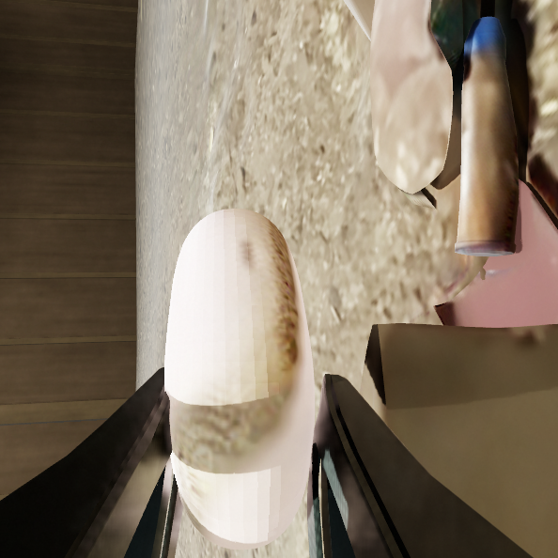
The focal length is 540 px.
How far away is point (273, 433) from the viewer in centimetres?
7.8

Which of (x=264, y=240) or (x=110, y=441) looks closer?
(x=110, y=441)

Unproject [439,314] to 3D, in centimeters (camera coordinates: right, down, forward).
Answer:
(9.9, 2.2, 34.4)

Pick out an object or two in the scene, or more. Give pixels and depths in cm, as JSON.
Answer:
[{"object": "pale pink rounded block", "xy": [262, 443], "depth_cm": 7.7}]

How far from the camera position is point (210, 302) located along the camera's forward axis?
0.087 m

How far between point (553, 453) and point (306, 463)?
4.05 inches

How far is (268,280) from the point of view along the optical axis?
9.2 centimetres

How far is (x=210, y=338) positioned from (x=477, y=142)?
225mm

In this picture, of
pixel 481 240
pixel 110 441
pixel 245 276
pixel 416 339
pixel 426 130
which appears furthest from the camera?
pixel 426 130

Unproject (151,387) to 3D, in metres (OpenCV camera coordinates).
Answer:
(-0.021, 0.018, 0.089)

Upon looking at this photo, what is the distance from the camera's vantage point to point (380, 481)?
65 mm

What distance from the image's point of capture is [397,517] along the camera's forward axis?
5.8cm

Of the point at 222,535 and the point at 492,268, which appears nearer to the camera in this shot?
the point at 222,535

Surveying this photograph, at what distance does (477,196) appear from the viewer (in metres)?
0.268

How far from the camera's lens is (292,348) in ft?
0.278

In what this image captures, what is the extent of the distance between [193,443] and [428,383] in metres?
0.089

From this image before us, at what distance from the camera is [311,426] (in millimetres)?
87
